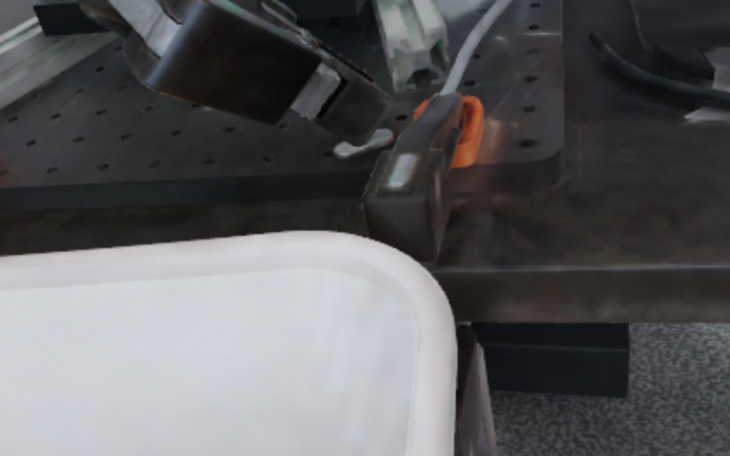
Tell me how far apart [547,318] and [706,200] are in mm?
66

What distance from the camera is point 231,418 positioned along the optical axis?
6.14 inches

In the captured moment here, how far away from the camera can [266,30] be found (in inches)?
8.48

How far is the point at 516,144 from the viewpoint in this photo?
296 millimetres

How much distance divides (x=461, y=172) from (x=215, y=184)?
0.10m

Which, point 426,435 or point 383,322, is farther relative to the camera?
point 383,322

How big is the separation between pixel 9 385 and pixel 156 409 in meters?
0.03

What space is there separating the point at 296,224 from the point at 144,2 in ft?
0.38

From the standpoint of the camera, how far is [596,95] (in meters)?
0.34

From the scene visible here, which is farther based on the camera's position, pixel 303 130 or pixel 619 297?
pixel 303 130

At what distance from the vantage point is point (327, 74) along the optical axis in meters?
0.26

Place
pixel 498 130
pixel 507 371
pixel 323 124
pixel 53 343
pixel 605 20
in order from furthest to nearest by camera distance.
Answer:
1. pixel 507 371
2. pixel 605 20
3. pixel 498 130
4. pixel 323 124
5. pixel 53 343

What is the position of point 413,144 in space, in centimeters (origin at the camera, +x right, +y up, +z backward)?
(1.5, 2.5, -24.4)

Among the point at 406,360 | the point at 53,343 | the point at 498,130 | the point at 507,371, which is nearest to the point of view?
the point at 406,360

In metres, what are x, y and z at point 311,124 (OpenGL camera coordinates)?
(-0.023, 0.043, -0.336)

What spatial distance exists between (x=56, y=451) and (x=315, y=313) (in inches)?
2.97

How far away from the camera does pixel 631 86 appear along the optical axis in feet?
1.11

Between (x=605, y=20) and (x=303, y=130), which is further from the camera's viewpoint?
(x=605, y=20)

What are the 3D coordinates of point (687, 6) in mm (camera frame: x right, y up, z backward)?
(148, 102, -377)

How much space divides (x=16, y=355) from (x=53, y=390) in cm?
1.1

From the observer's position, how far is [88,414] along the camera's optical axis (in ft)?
0.53

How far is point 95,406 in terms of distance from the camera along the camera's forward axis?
0.521 feet

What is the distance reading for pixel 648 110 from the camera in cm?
32.2
